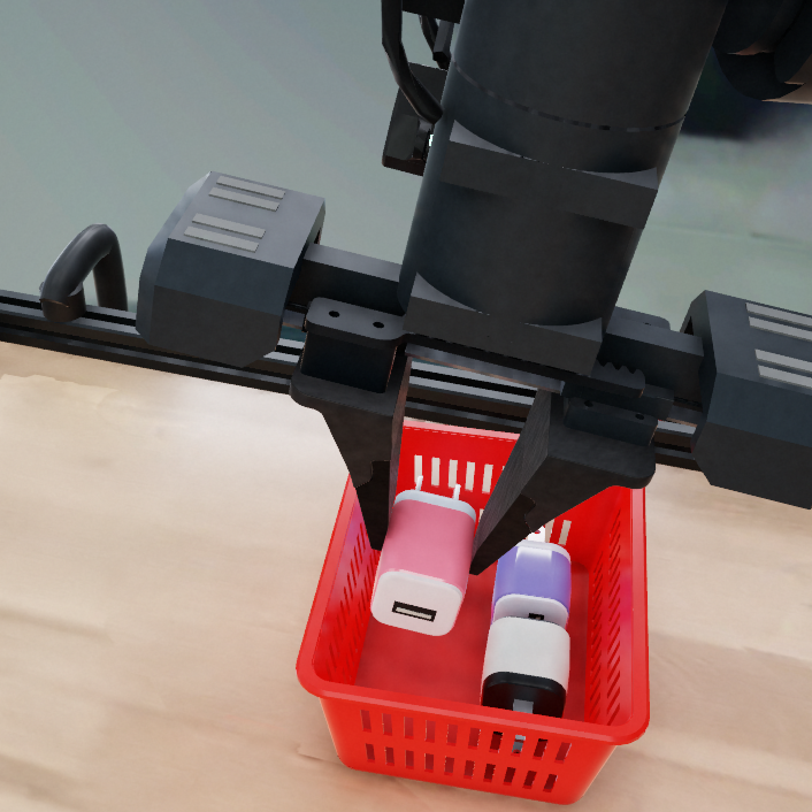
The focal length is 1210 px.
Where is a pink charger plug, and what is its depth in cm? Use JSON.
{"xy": [428, 582], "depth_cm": 35.7}
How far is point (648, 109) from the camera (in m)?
0.265
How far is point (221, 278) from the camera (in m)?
0.306
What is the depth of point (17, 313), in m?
0.608
